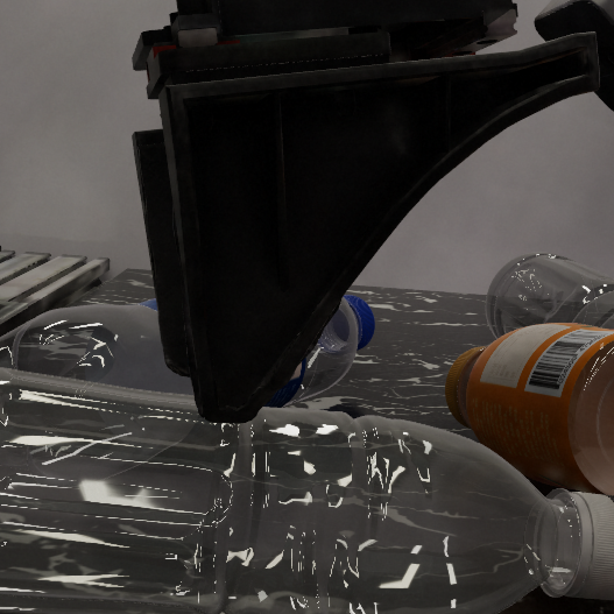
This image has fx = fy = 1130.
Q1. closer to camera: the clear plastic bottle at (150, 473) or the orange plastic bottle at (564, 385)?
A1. clear plastic bottle

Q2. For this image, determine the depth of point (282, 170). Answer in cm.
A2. 25.2

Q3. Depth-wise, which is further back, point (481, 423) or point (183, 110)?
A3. point (481, 423)

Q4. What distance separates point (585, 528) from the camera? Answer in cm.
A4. 32.5

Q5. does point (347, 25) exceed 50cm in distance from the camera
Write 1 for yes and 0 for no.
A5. 0

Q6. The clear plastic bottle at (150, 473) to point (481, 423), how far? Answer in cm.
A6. 19.9

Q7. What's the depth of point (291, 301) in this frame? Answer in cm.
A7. 26.7

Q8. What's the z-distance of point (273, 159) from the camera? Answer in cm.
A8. 25.1

